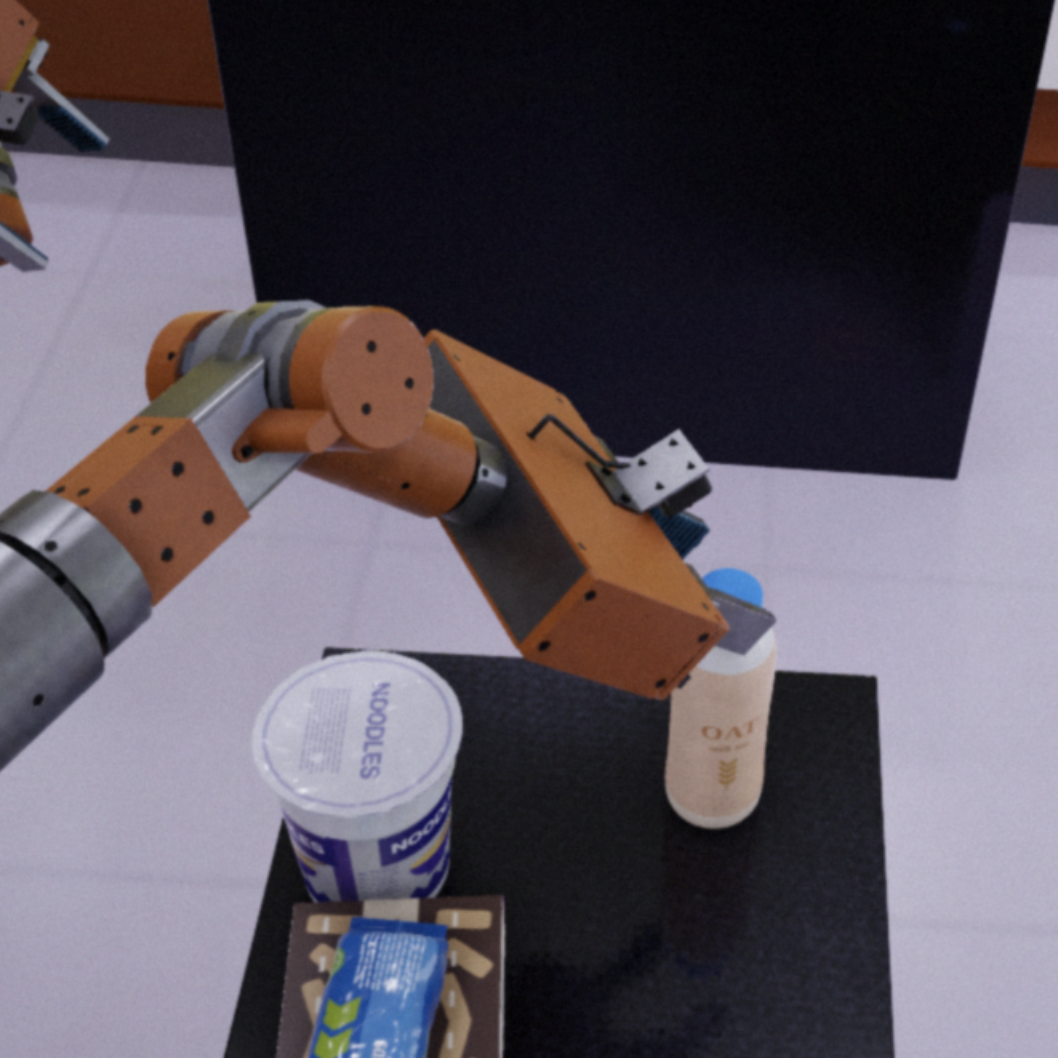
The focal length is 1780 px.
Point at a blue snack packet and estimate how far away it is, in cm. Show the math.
Position in the image: (389, 1015)
Endpoints: (325, 987), (434, 1011)
Span in pixels = sqrt((434 - 325)**2 + (1011 - 987)**2) = 112 px
Real span ~ 5.0 cm
Distance = focal length * real span / span in pixels = 1780 * 5.0 / 112 = 79.5 cm
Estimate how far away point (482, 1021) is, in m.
0.82
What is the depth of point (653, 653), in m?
0.71
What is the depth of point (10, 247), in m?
1.13
